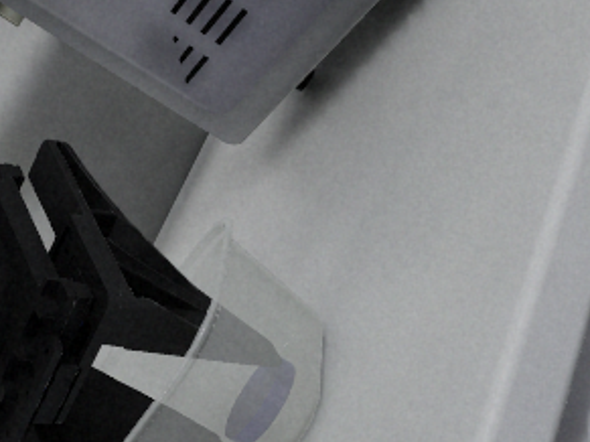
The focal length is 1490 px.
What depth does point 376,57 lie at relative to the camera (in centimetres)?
77.8

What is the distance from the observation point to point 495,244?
473mm

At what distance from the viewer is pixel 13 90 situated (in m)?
1.053

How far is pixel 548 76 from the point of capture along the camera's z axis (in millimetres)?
519

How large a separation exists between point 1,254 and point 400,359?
0.499 feet

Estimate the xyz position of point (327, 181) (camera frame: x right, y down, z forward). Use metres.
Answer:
(0.016, -0.019, 0.720)

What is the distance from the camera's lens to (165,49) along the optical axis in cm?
84.9

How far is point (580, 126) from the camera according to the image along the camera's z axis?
0.469m

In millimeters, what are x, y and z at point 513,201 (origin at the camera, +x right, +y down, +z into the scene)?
(70, -6, 480)

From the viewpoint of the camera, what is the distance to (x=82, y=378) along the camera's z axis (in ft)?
1.721

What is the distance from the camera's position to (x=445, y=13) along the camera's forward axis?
701 mm

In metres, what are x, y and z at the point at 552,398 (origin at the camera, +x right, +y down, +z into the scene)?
(0.072, 0.050, 0.418)

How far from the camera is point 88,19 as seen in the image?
849 millimetres
